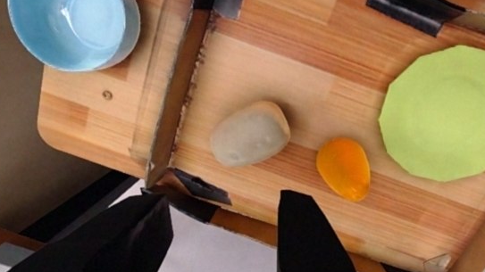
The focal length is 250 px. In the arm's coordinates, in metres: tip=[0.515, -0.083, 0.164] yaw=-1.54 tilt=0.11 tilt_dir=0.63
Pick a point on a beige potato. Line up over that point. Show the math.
Beige potato: pixel (238, 133)
Spot straight below the gripper: (250, 145)
Offset right in the picture ~ -0.007 m
Offset up in the picture ~ 0.007 m
Picture right, in the arm's axes = (cos(yaw), sin(yaw)) = (cos(-1.54), sin(-1.54)) = (0.031, -1.000)
Picture up, in the arm's axes = (-sin(yaw), cos(yaw)) = (1.000, 0.031)
Move = offset right * picture right + offset up * picture up = -0.007 * (0.031, -1.000) + 0.007 * (1.000, 0.031) = (0.007, 0.007) m
Goal = tip + move = (0.515, -0.083) + (0.007, 0.007) = (0.522, -0.076) m
Distance to move = sqrt(0.007**2 + 0.007**2) = 0.010 m
Lined up before the move (within 0.02 m)? 0.010 < 0.02, so yes
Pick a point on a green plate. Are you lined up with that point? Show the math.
Green plate: pixel (472, 116)
Spot straight below the gripper: (250, 145)
Offset right in the picture ~ 0.154 m
Offset up in the picture ~ 0.011 m
Picture right, in the arm's axes = (cos(yaw), sin(yaw)) = (cos(-1.54), sin(-1.54)) = (0.031, -1.000)
Picture up, in the arm's axes = (-sin(yaw), cos(yaw)) = (1.000, 0.031)
Move = offset right * picture right + offset up * picture up = 0.154 * (0.031, -1.000) + 0.011 * (1.000, 0.031) = (0.016, -0.154) m
Goal = tip + move = (0.515, -0.083) + (0.016, -0.154) = (0.531, -0.237) m
Distance to move = sqrt(0.016**2 + (-0.154)**2) = 0.155 m
Lined up (within 0.02 m)? 0.155 >= 0.02, so no
